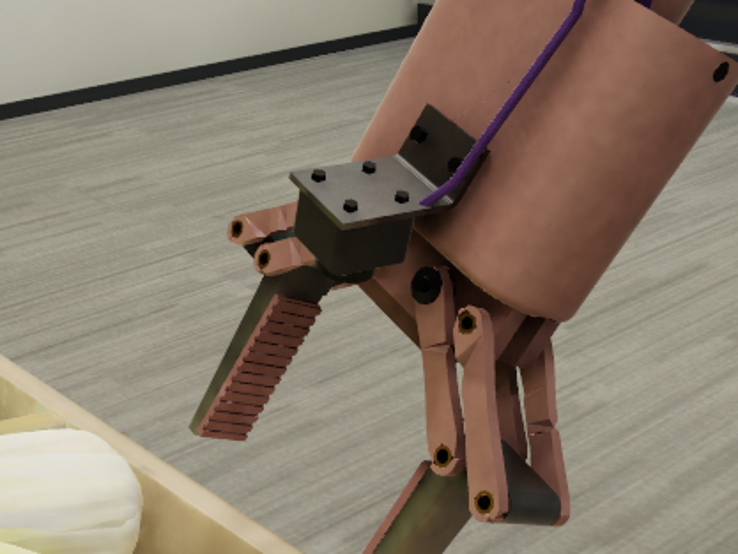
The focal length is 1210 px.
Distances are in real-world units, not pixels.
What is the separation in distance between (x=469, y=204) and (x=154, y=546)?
0.251 meters

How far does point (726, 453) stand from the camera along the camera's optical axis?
178.9 cm

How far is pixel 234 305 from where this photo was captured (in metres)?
2.317

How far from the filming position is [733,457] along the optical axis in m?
1.780

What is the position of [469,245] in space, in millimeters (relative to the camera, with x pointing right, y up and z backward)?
(26, 8, -319)

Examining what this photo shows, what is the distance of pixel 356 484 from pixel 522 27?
4.748ft

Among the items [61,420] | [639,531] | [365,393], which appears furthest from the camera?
[365,393]

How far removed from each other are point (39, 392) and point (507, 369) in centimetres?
30.2

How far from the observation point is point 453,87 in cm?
33.2

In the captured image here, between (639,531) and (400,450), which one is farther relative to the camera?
(400,450)

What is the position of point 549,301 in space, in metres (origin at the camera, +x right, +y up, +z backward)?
(0.047, -0.006, -0.317)

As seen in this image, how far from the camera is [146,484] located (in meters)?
0.501

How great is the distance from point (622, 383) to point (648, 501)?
358 mm

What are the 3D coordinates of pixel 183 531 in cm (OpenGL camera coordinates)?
(-7.5, -10.3, -48.5)

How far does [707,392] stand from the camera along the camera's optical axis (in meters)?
1.970

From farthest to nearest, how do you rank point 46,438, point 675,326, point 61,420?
1. point 675,326
2. point 61,420
3. point 46,438

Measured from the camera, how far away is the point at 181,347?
2.143 metres

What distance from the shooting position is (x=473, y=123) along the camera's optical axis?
0.325 metres

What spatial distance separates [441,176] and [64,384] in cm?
178.1

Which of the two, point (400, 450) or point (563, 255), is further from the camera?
point (400, 450)

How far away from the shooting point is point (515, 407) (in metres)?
0.341

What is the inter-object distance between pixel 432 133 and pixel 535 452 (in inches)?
3.60

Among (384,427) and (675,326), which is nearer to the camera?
(384,427)
